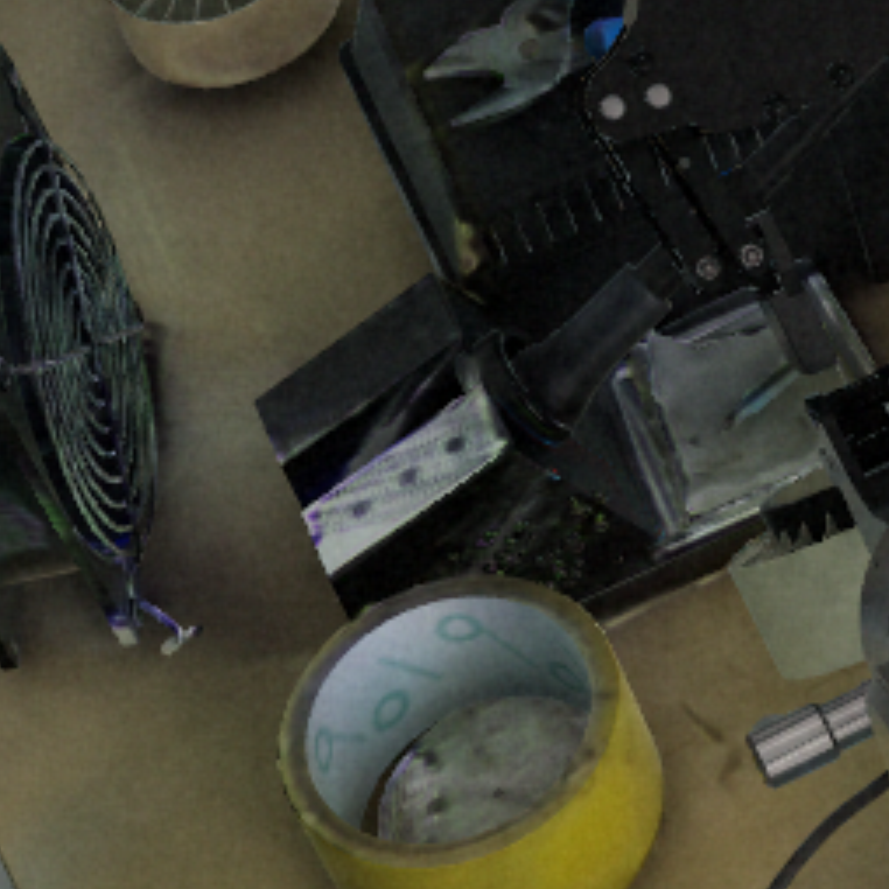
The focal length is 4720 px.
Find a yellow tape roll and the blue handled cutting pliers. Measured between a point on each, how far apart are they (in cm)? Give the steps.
Yellow tape roll: pixel (362, 726), depth ≈ 121.6 cm
Blue handled cutting pliers: pixel (530, 40), depth ≈ 125.4 cm
Gap in the image plane ≈ 18.5 cm
Depth gap = 125.4 - 121.6 = 3.8 cm
Total distance = sqrt(gap in the image plane^2 + depth gap^2) = sqrt(18.5^2 + 3.8^2) = 18.9 cm
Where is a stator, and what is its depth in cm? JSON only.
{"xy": [218, 15], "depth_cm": 136.8}
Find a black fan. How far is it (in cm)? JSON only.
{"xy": [15, 428], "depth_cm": 119.7}
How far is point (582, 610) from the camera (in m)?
1.19
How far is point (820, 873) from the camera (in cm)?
118.5
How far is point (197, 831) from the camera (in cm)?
123.4
